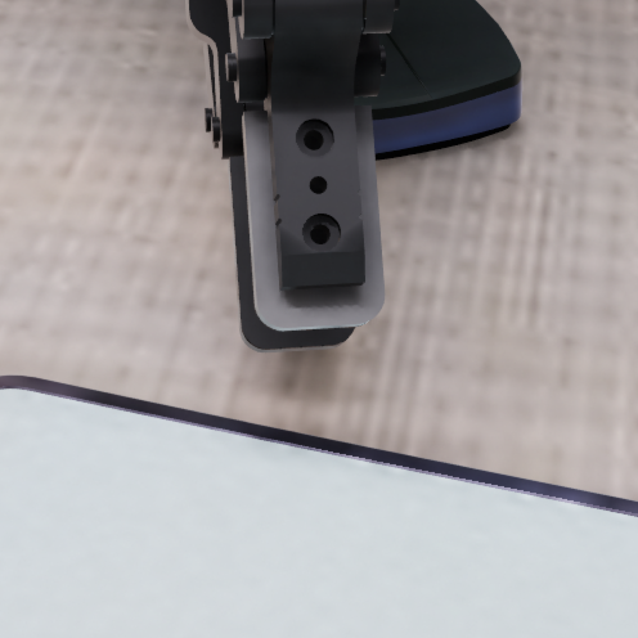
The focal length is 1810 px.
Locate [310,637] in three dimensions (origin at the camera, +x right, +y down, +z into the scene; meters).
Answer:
(-0.001, 0.053, 0.302)

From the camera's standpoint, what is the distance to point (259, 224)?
0.308 m

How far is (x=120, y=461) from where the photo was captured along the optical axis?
33.3 centimetres

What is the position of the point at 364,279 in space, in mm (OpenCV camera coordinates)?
(8, -7, 304)

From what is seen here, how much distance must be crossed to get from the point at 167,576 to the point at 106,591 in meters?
0.011

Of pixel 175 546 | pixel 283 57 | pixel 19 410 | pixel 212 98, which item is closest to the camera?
pixel 283 57

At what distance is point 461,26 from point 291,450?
0.140 m

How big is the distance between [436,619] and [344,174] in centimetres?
7.7

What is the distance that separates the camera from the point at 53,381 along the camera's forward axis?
34.9cm

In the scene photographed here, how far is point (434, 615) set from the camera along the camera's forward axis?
308 mm

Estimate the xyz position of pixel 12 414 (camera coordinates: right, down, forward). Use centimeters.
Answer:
(-5.8, 1.8, 34.1)

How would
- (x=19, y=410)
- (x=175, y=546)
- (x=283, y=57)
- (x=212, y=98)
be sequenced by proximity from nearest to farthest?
(x=283, y=57)
(x=175, y=546)
(x=19, y=410)
(x=212, y=98)

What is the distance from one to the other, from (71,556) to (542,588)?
8.2 cm

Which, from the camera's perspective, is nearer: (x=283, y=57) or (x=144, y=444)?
(x=283, y=57)

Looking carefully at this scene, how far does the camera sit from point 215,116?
369 millimetres

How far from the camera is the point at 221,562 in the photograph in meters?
0.315

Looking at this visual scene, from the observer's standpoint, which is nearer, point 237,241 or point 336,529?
point 336,529

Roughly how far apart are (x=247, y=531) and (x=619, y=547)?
6.6 centimetres

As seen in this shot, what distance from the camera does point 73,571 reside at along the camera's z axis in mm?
311

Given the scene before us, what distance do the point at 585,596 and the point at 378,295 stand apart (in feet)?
0.207

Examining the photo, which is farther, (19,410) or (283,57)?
(19,410)

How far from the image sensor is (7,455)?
13.10 inches

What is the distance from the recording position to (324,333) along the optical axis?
34.5cm
